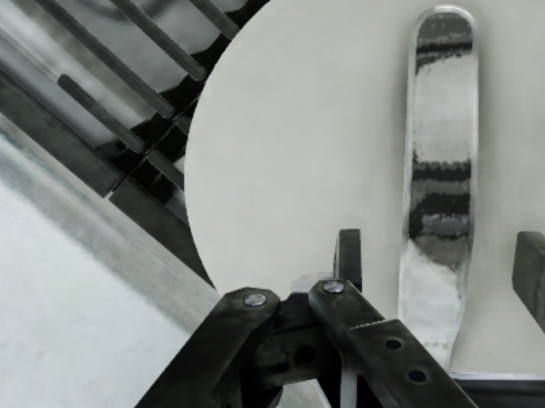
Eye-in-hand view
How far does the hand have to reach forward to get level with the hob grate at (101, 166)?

169 mm along the approach axis.

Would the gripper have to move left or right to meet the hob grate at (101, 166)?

Left!

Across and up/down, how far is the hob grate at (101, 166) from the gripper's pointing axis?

You'd move 198 mm left and 22 mm down.

